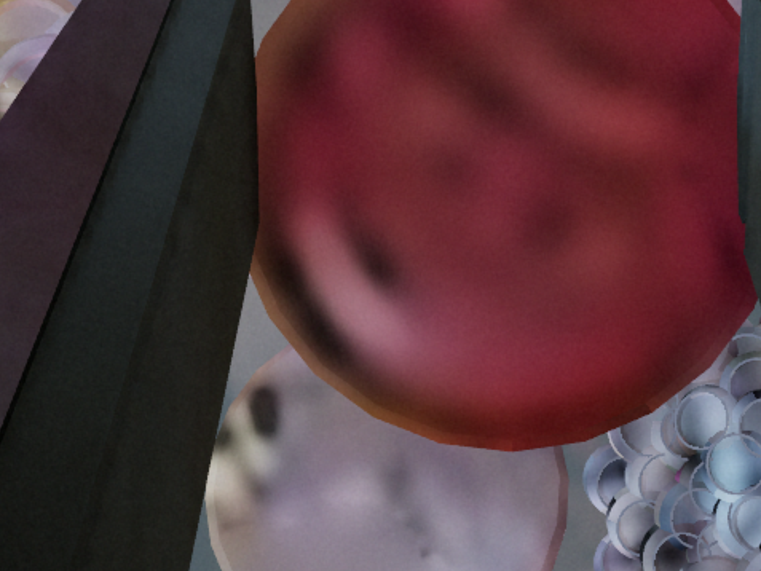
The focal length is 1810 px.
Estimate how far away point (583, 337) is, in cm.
8.2
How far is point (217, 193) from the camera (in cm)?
6.7
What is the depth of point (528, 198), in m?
0.082
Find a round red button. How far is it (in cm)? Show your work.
Position in the image: (471, 115)
Edge pixels: (258, 188), (736, 157)
Span in pixels = √((736 − 258)² + (188 − 157)²) = 479 px
Actual span ≈ 2.1 cm
Depth = focal length × actual span / span in pixels = 1810 × 2.1 / 479 = 7.9 cm
